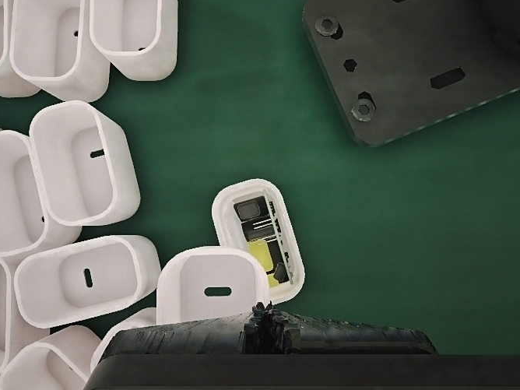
the empty white housing near (131, 12) separation from fingertips (centimetres) = 17.6
